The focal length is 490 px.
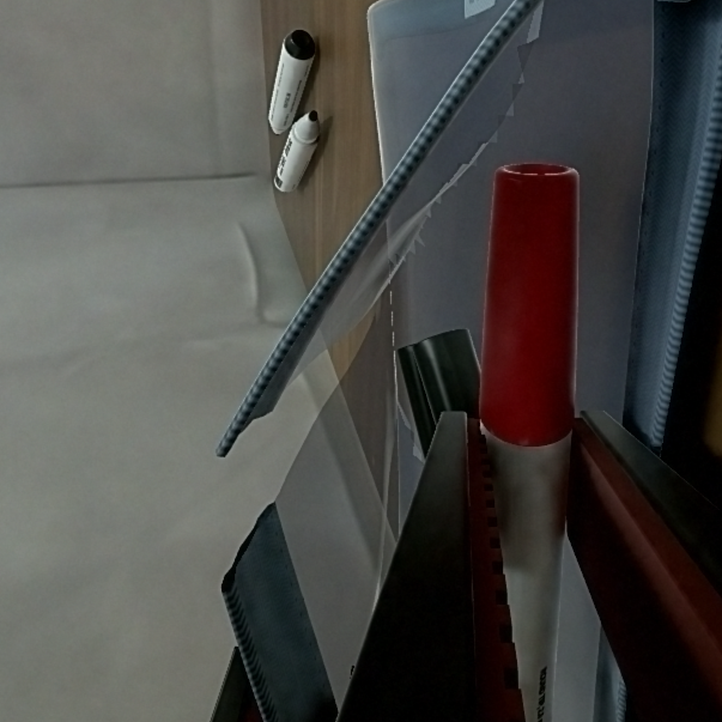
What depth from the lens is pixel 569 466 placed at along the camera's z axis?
86mm

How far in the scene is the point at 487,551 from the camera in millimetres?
54

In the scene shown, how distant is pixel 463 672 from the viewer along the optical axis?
1.57 inches

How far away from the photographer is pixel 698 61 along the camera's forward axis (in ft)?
0.161

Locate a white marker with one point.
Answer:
[298,48]

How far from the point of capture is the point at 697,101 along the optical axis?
0.051 meters

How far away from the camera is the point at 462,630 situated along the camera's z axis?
0.043 metres

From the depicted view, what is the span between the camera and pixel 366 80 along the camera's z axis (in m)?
0.180

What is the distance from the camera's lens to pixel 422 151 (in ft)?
0.163

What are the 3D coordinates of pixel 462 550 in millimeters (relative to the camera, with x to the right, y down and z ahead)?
(11, 16, 53)
